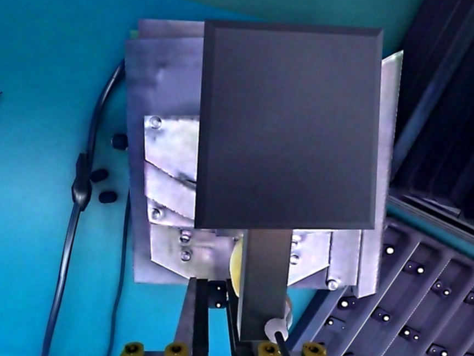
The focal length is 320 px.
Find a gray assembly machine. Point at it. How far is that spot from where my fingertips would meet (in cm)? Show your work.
Where the fingertips would meet: pixel (217, 294), depth ≈ 20.9 cm
Gray assembly machine: pixel (215, 171), depth ≈ 5.8 cm
Ahead = object depth - fingertip depth = 5.8 - 20.9 = -15.1 cm
Right of the fingertips ≈ -0.5 cm
Down from the fingertips ≈ -7.2 cm
Straight-line distance = √(ahead² + right² + down²) = √((-15.1)² + (-0.5)² + (-7.2)²) = 16.7 cm
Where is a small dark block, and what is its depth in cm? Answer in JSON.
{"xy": [337, 323], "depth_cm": 31.0}
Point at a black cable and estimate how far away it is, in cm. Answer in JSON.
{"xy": [80, 188], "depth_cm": 26.3}
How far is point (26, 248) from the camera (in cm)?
31.0
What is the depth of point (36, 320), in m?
0.324
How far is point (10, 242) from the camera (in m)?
0.309
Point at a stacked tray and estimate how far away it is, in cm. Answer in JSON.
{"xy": [453, 116], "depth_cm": 20.2}
